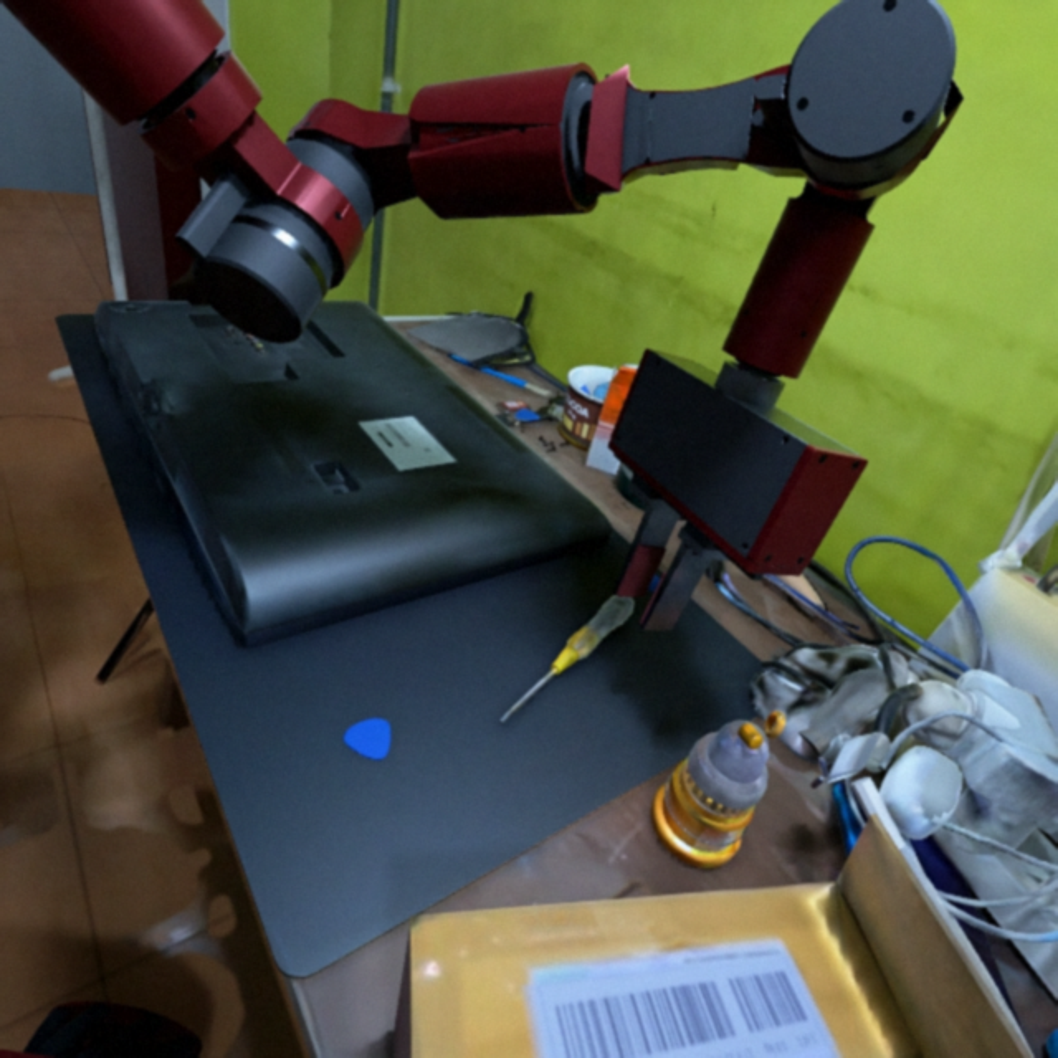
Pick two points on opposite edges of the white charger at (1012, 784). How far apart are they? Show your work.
Real span ≈ 3.9 cm
Edge pixels: (1001, 805), (1034, 747)
Apparent span = √((1034 − 1001)² + (805 − 747)²) = 67 px
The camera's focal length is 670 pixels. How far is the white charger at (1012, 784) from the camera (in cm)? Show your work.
Depth = focal length × real span / apparent span = 670 × 3.9 / 67 = 39.0 cm
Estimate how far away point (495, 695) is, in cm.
46.9
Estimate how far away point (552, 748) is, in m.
0.443
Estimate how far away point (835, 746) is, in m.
0.470
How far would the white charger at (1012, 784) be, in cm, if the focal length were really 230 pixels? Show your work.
Depth = focal length × real span / apparent span = 230 × 3.9 / 67 = 13.4 cm
